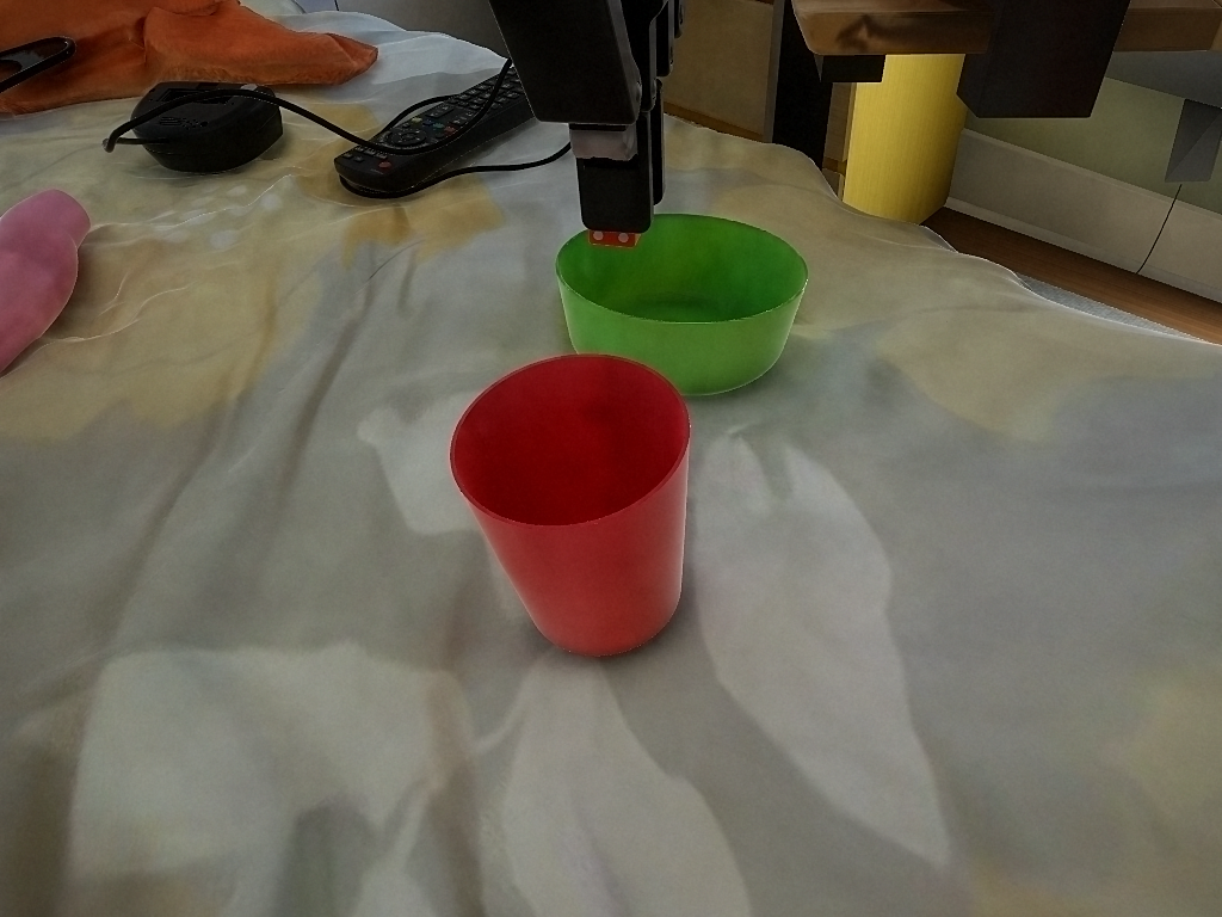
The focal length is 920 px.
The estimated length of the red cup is 101 mm.
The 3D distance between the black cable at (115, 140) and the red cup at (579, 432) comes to 327 mm.
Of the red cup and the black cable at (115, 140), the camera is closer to the red cup.
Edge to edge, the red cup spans 69 mm.
